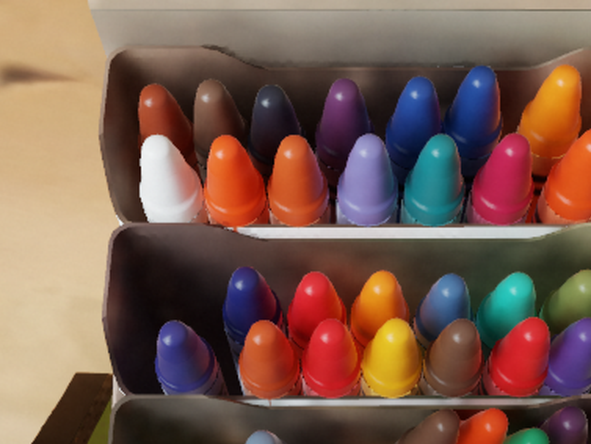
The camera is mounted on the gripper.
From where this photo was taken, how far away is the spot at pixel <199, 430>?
16.5 cm.
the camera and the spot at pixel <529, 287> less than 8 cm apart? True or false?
False.
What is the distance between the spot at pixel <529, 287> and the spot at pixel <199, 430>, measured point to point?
5.1 cm.
